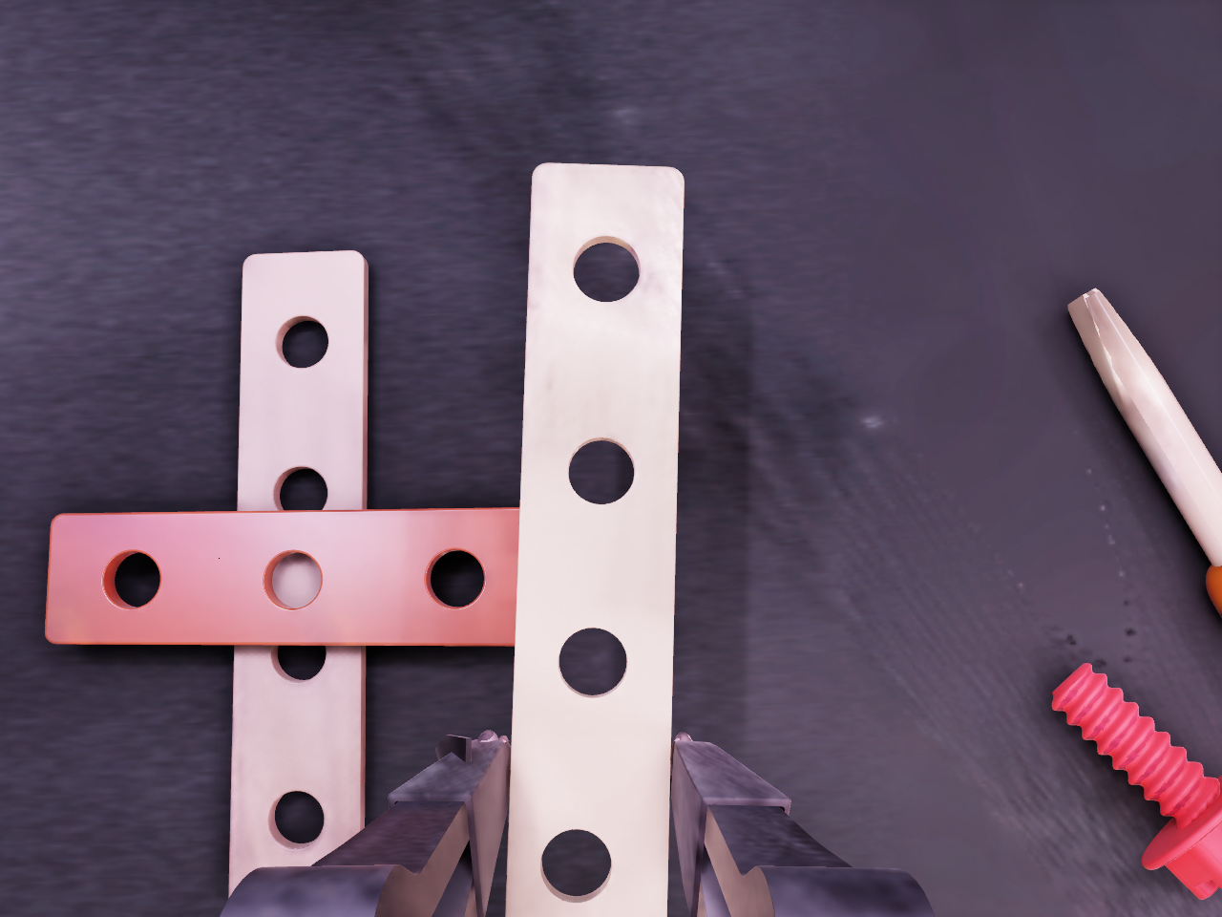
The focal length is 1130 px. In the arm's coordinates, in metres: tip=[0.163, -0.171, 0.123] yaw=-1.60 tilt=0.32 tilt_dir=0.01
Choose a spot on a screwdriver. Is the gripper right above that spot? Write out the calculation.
Screwdriver: pixel (1097, 327)
Where the gripper would land: (597, 727)
Gap right in the image ≈ 0.111 m
Gap up in the image ≈ 0.089 m
Image right, in the arm's axes = (cos(yaw), sin(yaw)) = (cos(-1.60), sin(-1.60)) = (-0.029, -1.000)
Image up, in the arm's axes = (-sin(yaw), cos(yaw)) = (1.000, -0.029)
Move = gap right × image right + gap up × image up = 0.111 × (-0.029, -1.000) + 0.089 × (1.000, -0.029) = (0.086, -0.114) m
Goal = tip + move = (0.163, -0.171) + (0.086, -0.114) = (0.249, -0.285) m
Length of the move = √(0.086² + (-0.114)²) = 0.143 m
Lined up (within 0.02 m)? 0.143 ≥ 0.02, so no
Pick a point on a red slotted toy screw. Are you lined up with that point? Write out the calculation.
Red slotted toy screw: pixel (1087, 696)
Where the gripper would land: (597, 727)
Gap right in the image ≈ 0.106 m
Gap up in the image ≈ 0.008 m
Image right, in the arm's axes = (cos(yaw), sin(yaw)) = (cos(-1.60), sin(-1.60)) = (-0.029, -1.000)
Image up, in the arm's axes = (-sin(yaw), cos(yaw)) = (1.000, -0.029)
Move = gap right × image right + gap up × image up = 0.106 × (-0.029, -1.000) + 0.008 × (1.000, -0.029) = (0.005, -0.106) m
Goal = tip + move = (0.163, -0.171) + (0.005, -0.106) = (0.168, -0.277) m
Length of the move = √(0.005² + (-0.106)²) = 0.106 m
Lined up (within 0.02 m)? 0.106 ≥ 0.02, so no
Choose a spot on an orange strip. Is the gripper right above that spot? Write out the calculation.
Orange strip: pixel (201, 606)
Where the gripper would land: (597, 727)
Gap right in the image ≈ -0.087 m
Gap up in the image ≈ 0.027 m
Image right, in the arm's axes = (cos(yaw), sin(yaw)) = (cos(-1.60), sin(-1.60)) = (-0.029, -1.000)
Image up, in the arm's axes = (-sin(yaw), cos(yaw)) = (1.000, -0.029)
Move = gap right × image right + gap up × image up = -0.087 × (-0.029, -1.000) + 0.027 × (1.000, -0.029) = (0.030, 0.086) m
Goal = tip + move = (0.163, -0.171) + (0.030, 0.086) = (0.193, -0.085) m
Length of the move = √(0.030² + 0.086²) = 0.091 m
Lined up (within 0.02 m)? 0.091 ≥ 0.02, so no
